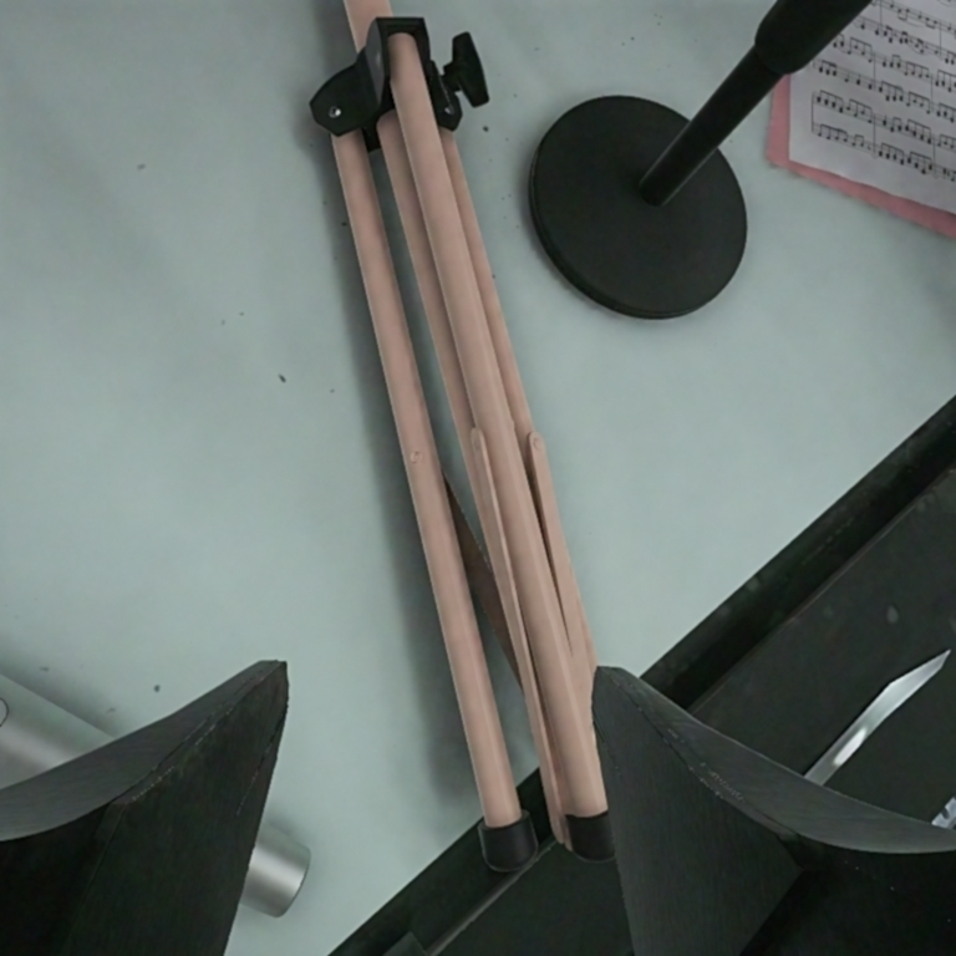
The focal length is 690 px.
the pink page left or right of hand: right
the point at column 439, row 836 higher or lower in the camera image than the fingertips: lower
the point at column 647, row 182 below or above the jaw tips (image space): above
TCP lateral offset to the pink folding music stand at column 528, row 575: right by 3 cm
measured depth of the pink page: 40 cm
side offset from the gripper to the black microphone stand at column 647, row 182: right by 9 cm
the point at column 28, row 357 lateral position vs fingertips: left by 16 cm
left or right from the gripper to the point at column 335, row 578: left
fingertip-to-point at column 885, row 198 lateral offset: right by 25 cm
